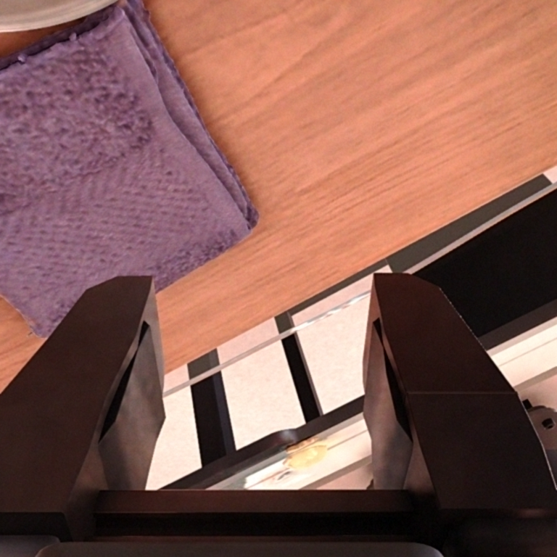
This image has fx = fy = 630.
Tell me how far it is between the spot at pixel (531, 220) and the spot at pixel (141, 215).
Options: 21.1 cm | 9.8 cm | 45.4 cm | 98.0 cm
45.4 cm

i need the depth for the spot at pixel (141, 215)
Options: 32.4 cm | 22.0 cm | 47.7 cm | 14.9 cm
22.0 cm

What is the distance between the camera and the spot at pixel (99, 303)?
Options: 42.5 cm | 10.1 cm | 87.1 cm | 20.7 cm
10.1 cm

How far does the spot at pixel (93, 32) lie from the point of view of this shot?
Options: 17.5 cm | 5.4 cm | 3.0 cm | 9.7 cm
17.5 cm

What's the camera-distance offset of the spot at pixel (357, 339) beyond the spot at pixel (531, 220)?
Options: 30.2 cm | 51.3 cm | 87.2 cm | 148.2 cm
87.2 cm

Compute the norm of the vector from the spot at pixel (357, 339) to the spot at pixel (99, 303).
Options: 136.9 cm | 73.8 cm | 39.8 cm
136.9 cm

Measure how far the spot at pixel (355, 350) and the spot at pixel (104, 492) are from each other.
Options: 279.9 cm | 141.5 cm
141.5 cm

